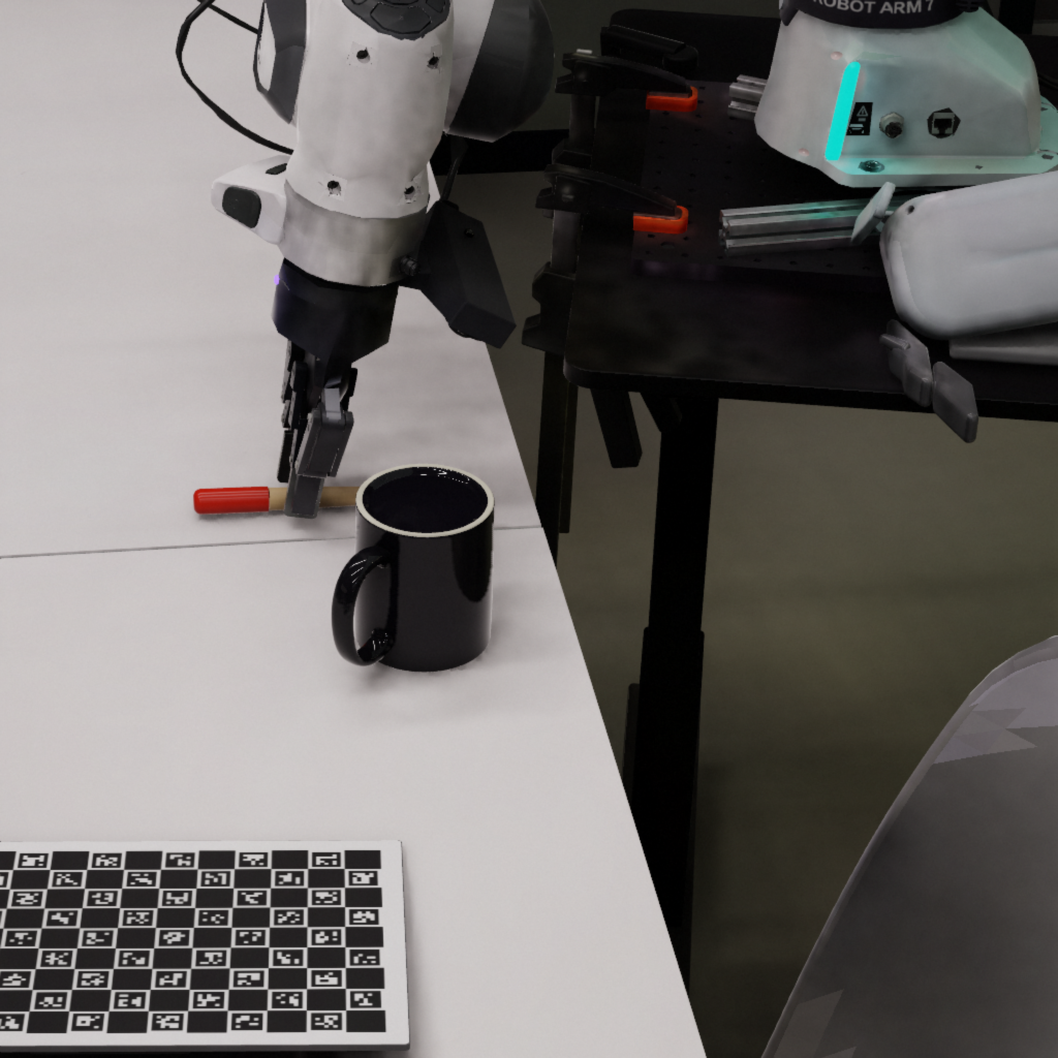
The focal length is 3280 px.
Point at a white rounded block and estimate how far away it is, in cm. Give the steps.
Pixel: (937, 246)
Edges: (954, 189), (954, 359)
Size in pixels = 359 - 189 = 170 px
True size: about 11.4 cm
Distance = focal length * true size / size in pixels = 3280 * 11.4 / 170 = 220.0 cm
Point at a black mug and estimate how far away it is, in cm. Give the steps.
Pixel: (434, 608)
Edges: (408, 671), (418, 464)
Size in pixels = sqrt((418 - 408)^2 + (671 - 464)^2) = 207 px
True size: about 12.4 cm
Distance = focal length * true size / size in pixels = 3280 * 12.4 / 207 = 196.5 cm
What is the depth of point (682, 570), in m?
2.582
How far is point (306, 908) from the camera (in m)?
1.742
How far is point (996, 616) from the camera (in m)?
3.351
